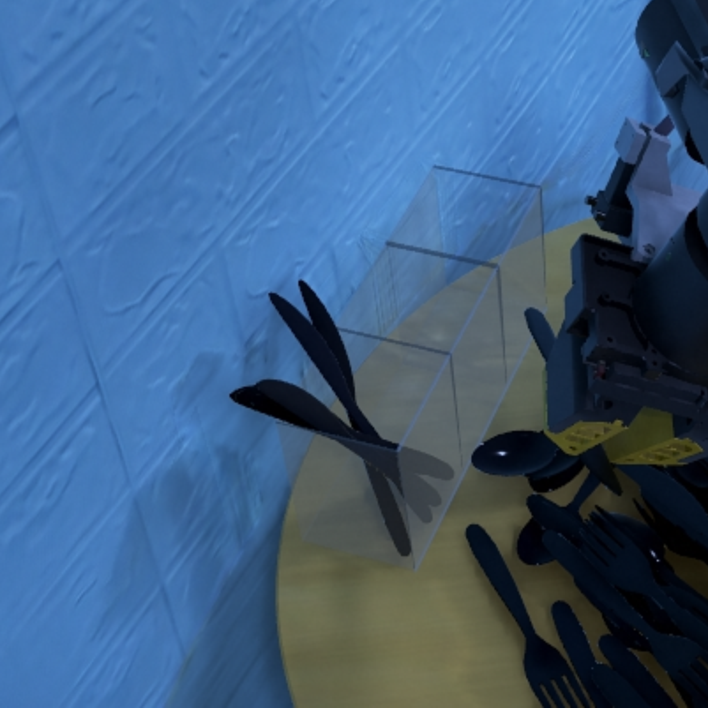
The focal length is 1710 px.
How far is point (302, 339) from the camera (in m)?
0.908
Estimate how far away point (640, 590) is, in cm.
89.8
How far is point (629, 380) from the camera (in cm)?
69.2
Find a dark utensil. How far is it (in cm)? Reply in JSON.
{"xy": [565, 525], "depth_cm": 93.3}
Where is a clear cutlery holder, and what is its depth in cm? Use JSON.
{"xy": [435, 384], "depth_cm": 90.4}
